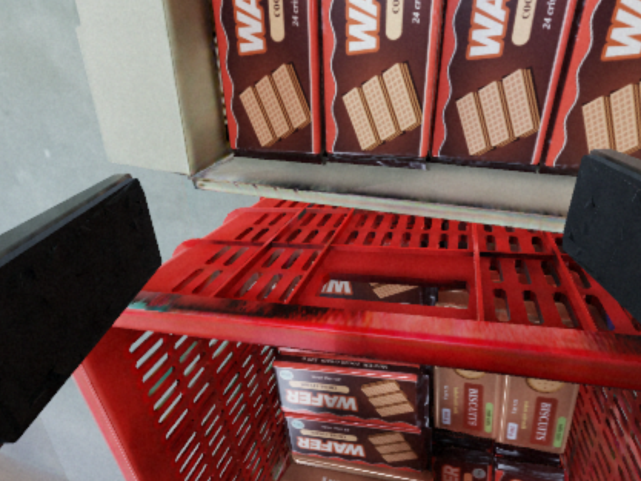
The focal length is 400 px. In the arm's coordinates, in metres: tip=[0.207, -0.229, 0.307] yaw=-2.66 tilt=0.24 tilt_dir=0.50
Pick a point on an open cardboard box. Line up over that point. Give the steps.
Open cardboard box: at (128, 72)
Where the gripper would land: (427, 86)
Offset right in the picture ≈ -0.217 m
Offset up in the picture ≈ 0.024 m
Picture right, in the arm's axes = (cos(yaw), sin(yaw)) = (cos(-2.66), sin(-2.66)) = (-0.886, -0.463)
Picture up, in the arm's axes = (-sin(yaw), cos(yaw)) = (0.463, -0.886)
Move = offset right × picture right + offset up × picture up = -0.217 × (-0.886, -0.463) + 0.024 × (0.463, -0.886) = (0.203, 0.079) m
New position = tip + move = (0.207, -0.229) + (0.203, 0.079) = (0.410, -0.150) m
Length of the move = √(0.203² + 0.079²) = 0.218 m
Lined up to begin with (within 0.02 m)? 0.218 ≥ 0.02, so no
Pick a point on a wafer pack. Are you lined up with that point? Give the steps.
Wafer pack: at (386, 3)
Where the gripper would land: (427, 86)
Offset right in the picture ≈ -0.031 m
Offset up in the picture ≈ 0.056 m
Picture right, in the arm's axes = (cos(yaw), sin(yaw)) = (cos(-2.66), sin(-2.66)) = (-0.886, -0.463)
Picture up, in the arm's axes = (-sin(yaw), cos(yaw)) = (0.463, -0.886)
Move = offset right × picture right + offset up × picture up = -0.031 × (-0.886, -0.463) + 0.056 × (0.463, -0.886) = (0.053, -0.035) m
New position = tip + move = (0.207, -0.229) + (0.053, -0.035) = (0.260, -0.264) m
Length of the move = √(0.053² + (-0.035)²) = 0.064 m
Lined up (within 0.02 m)? 0.064 ≥ 0.02, so no
